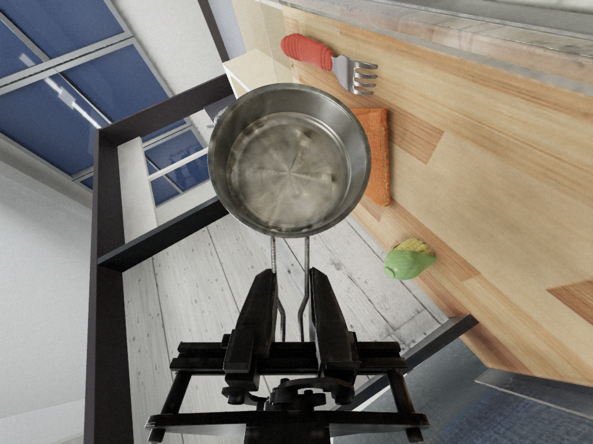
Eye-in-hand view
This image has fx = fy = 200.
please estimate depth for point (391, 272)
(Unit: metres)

0.204

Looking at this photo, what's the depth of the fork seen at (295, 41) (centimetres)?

20.2

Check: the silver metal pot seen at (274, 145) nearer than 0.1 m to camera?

no

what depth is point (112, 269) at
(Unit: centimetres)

33.1

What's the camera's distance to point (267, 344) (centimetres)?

8.4

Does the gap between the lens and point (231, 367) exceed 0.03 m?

yes

